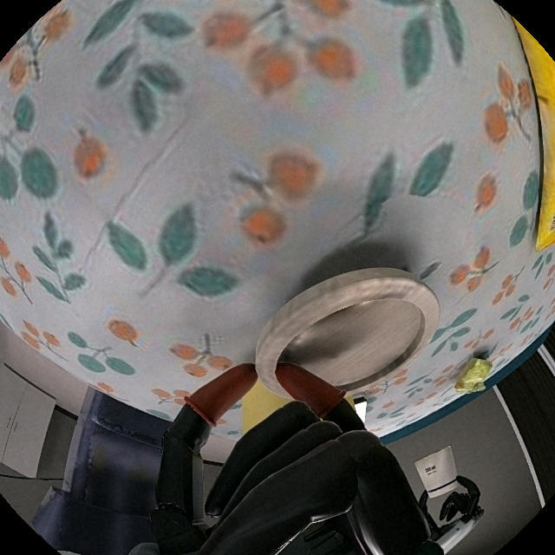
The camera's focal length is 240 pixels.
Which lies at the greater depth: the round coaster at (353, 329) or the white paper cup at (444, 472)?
white paper cup
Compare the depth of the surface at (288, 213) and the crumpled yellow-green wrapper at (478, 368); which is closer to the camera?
surface at (288, 213)
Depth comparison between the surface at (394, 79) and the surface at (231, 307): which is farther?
surface at (231, 307)
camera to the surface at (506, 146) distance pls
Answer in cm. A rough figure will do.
9
